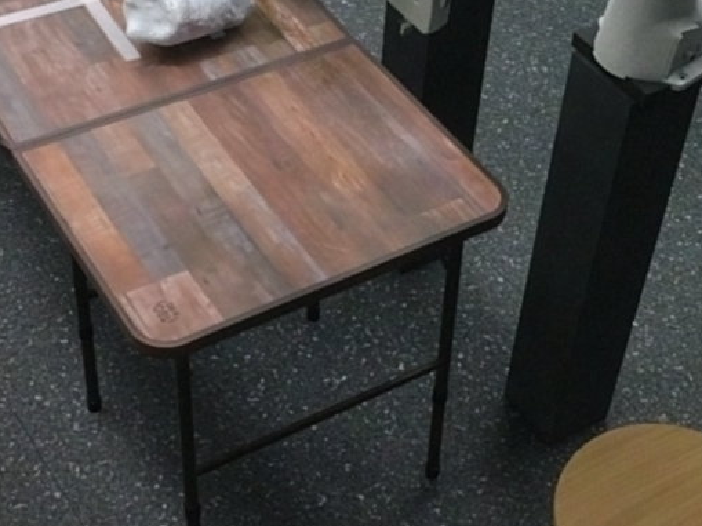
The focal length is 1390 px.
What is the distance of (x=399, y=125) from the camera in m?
2.14

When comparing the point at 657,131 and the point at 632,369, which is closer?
the point at 657,131

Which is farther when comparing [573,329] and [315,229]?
[573,329]

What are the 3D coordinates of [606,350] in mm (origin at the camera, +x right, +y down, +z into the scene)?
(451, 154, 2473)

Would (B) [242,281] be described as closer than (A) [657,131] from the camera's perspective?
Yes

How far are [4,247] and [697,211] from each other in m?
1.50

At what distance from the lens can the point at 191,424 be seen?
2059 mm

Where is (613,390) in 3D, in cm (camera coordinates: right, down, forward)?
(48.5, 23.5, 259.3)

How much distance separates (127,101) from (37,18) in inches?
10.54

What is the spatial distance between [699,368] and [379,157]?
3.281 feet

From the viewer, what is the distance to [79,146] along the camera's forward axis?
2.07m

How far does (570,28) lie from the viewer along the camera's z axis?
352.4 centimetres

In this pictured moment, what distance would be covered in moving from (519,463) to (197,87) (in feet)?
3.07

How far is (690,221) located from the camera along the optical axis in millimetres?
3049

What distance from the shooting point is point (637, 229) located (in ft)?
7.39

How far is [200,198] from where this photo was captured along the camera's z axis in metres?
2.00

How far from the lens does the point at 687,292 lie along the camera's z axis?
2898 millimetres
